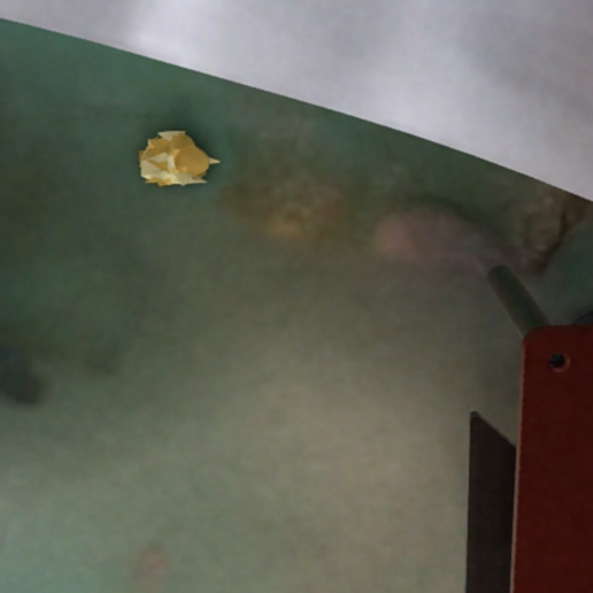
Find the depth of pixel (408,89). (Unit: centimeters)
21.9 cm.
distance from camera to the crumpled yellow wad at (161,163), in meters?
0.678 m.
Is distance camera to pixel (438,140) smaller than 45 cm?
Yes.
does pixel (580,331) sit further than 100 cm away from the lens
No.
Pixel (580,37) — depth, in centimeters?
21.4 cm.
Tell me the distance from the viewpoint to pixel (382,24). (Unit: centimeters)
21.4 cm.
